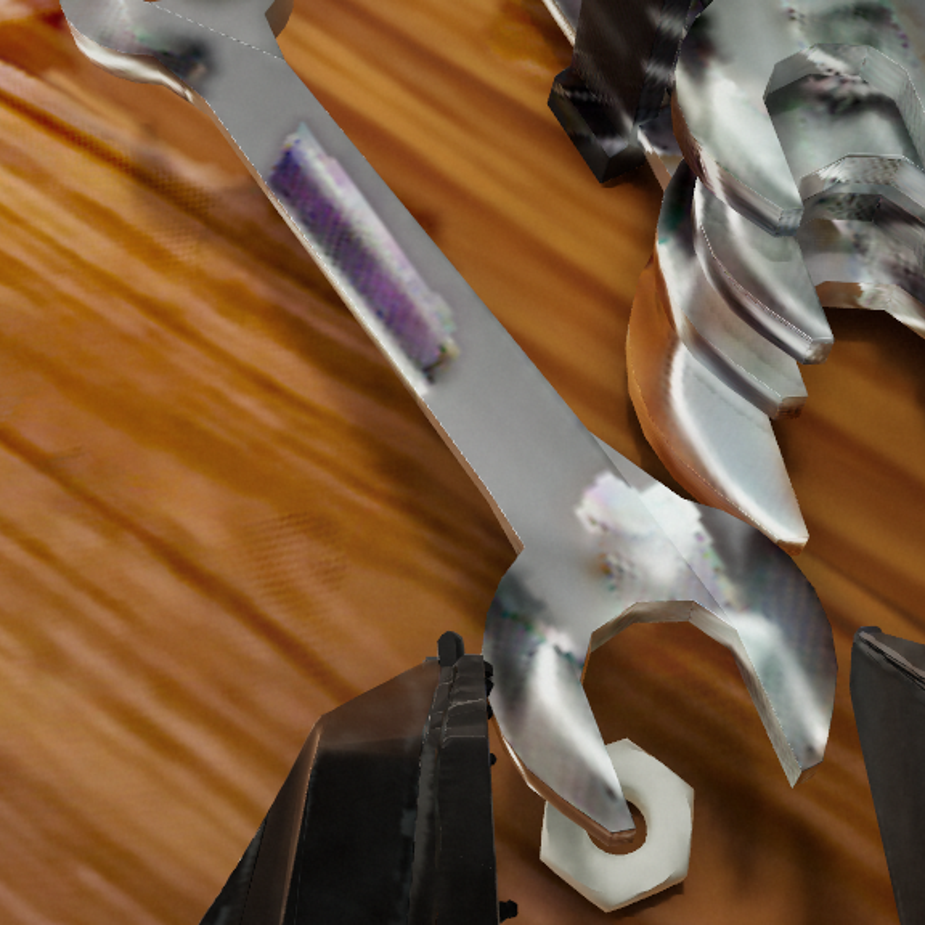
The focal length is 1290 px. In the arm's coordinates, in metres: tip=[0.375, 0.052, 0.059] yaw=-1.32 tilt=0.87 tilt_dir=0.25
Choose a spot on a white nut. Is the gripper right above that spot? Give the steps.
White nut: pixel (667, 863)
Spot straight below the gripper: (628, 748)
Offset right in the picture ≈ 0.004 m
Offset up in the picture ≈ -0.011 m
Picture right, in the arm's axes = (cos(yaw), sin(yaw)) = (cos(-1.32), sin(-1.32)) = (0.248, -0.969)
Picture up, in the arm's axes = (-sin(yaw), cos(yaw)) = (0.969, 0.248)
Move = offset right × picture right + offset up × picture up = 0.004 × (0.248, -0.969) + (-0.011) × (0.969, 0.248) = (-0.010, -0.007) m
Goal = tip + move = (0.375, 0.052) + (-0.010, -0.007) = (0.365, 0.045) m
Distance to move = √((-0.010)² + (-0.007)²) = 0.012 m
Lined up (within 0.02 m)? 0.012 < 0.02, so yes
